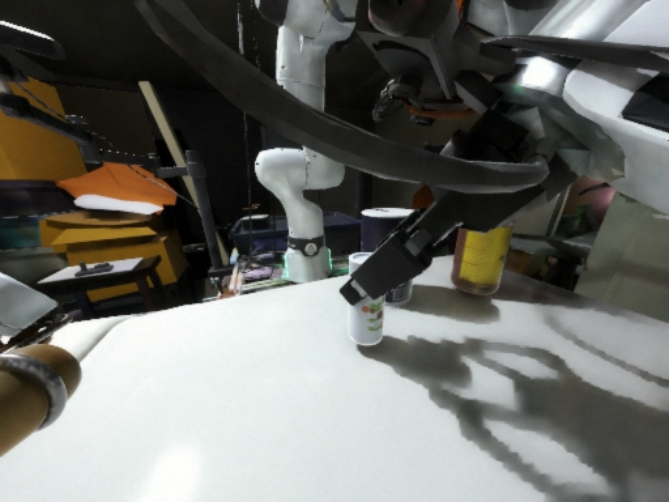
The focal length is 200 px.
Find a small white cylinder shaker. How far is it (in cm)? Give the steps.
Pixel: (371, 320)
Edges: (347, 319), (383, 319)
Apparent size = 383 − 347 = 36 px
True size ≈ 3.8 cm
Distance = focal length × true size ÷ apparent size = 200 × 3.8 ÷ 36 = 21.1 cm
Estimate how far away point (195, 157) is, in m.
0.679
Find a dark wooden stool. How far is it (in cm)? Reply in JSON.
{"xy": [76, 284], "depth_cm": 95.5}
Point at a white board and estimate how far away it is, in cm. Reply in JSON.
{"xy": [62, 273], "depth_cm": 98.6}
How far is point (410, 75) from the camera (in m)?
0.113
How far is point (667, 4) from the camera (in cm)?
6.5
